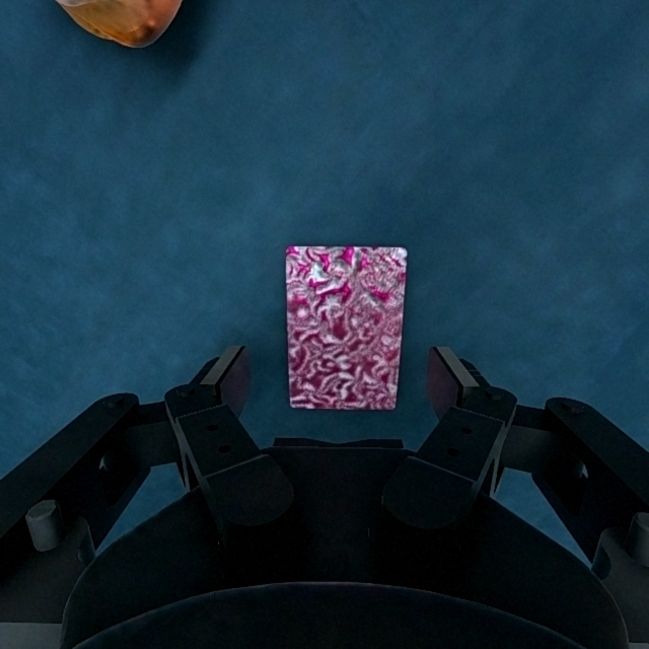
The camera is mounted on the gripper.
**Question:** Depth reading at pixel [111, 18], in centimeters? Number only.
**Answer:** 11.6

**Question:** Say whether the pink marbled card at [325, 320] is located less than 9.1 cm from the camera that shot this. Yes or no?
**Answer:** no

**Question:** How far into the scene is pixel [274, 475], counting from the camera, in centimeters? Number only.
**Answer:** 6.5

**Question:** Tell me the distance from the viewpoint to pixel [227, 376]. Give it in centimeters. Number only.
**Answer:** 12.4

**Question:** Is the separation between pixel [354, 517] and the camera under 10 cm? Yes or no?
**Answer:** yes

